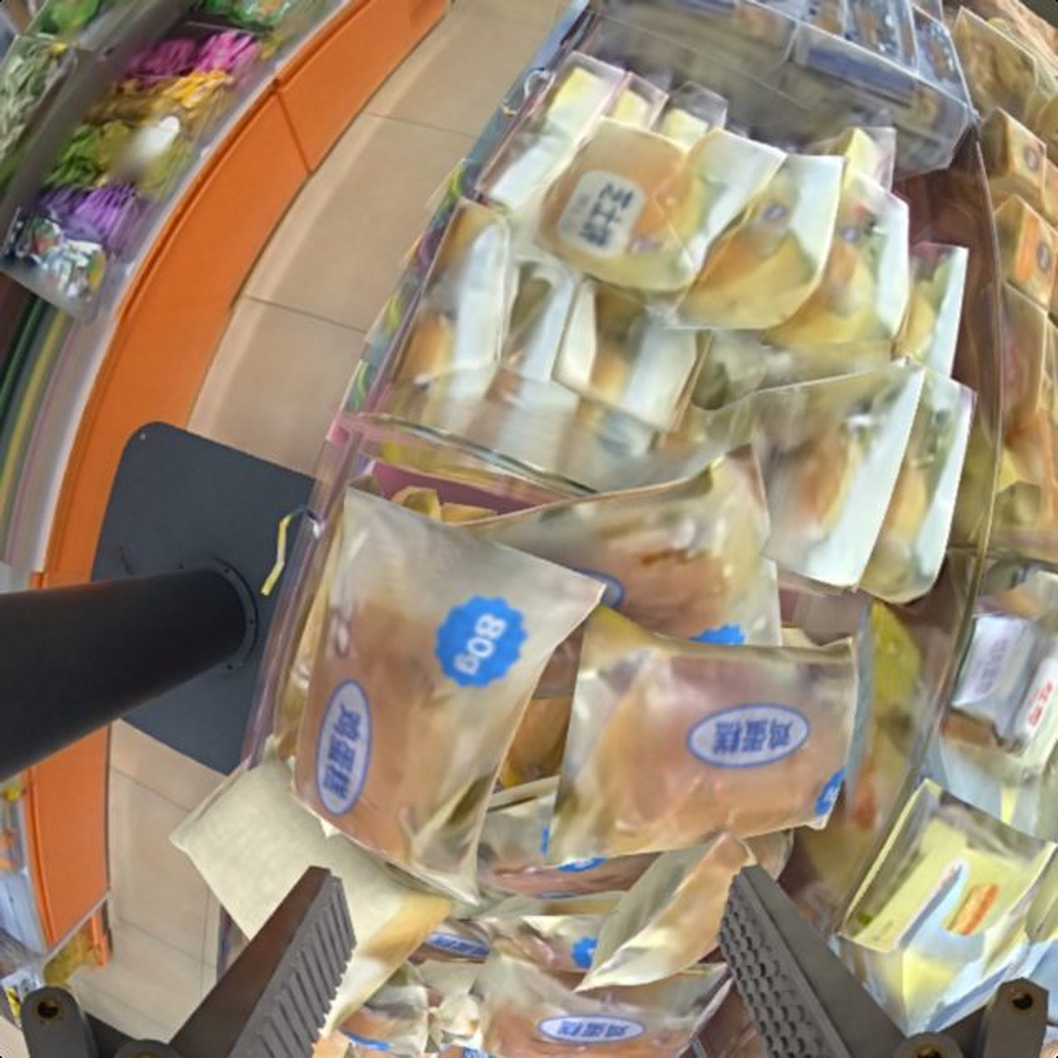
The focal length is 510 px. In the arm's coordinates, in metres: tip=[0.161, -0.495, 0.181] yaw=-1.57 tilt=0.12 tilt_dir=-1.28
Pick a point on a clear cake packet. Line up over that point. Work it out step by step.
Clear cake packet: pixel (714, 723)
Spot straight below the gripper: (500, 712)
Gap right in the image ≈ 0.065 m
Gap up in the image ≈ 0.020 m (as if seen from straight overhead; perspective puts the point's pixel below the landing spot)
Image right, in the arm's axes = (cos(yaw), sin(yaw)) = (cos(-1.57), sin(-1.57)) = (0.001, -1.000)
Image up, in the arm's axes = (-sin(yaw), cos(yaw)) = (1.000, 0.001)
Move = gap right × image right + gap up × image up = 0.065 × (0.001, -1.000) + 0.020 × (1.000, 0.001) = (0.020, -0.065) m
New position = tip + move = (0.161, -0.495) + (0.020, -0.065) = (0.181, -0.560) m
Length of the move = √(0.020² + (-0.065)²) = 0.068 m
Lined up before the move (within 0.02 m)? 0.068 ≥ 0.02, so no
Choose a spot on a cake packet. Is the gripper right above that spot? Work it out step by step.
Cake packet: pixel (427, 638)
Spot straight below the gripper: (500, 712)
Gap right in the image ≈ -0.026 m
Gap up in the image ≈ 0.051 m
Image right, in the arm's axes = (cos(yaw), sin(yaw)) = (cos(-1.57), sin(-1.57)) = (0.001, -1.000)
Image up, in the arm's axes = (-sin(yaw), cos(yaw)) = (1.000, 0.001)
Move = gap right × image right + gap up × image up = -0.026 × (0.001, -1.000) + 0.051 × (1.000, 0.001) = (0.051, 0.026) m
New position = tip + move = (0.161, -0.495) + (0.051, 0.026) = (0.212, -0.469) m
Length of the move = √(0.051² + 0.026²) = 0.057 m
Lined up (within 0.02 m)? 0.057 ≥ 0.02, so no
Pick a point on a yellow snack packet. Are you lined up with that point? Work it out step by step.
Yellow snack packet: pixel (949, 822)
Spot straight below the gripper: (500, 712)
Gap right in the image ≈ 0.168 m
Gap up in the image ≈ -0.033 m
Image right, in the arm's axes = (cos(yaw), sin(yaw)) = (cos(-1.57), sin(-1.57)) = (0.001, -1.000)
Image up, in the arm's axes = (-sin(yaw), cos(yaw)) = (1.000, 0.001)
Move = gap right × image right + gap up × image up = 0.168 × (0.001, -1.000) + (-0.033) × (1.000, 0.001) = (-0.033, -0.168) m
New position = tip + move = (0.161, -0.495) + (-0.033, -0.168) = (0.128, -0.663) m
Length of the move = √((-0.033)² + (-0.168)²) = 0.171 m
Lined up (within 0.02 m)? 0.171 ≥ 0.02, so no
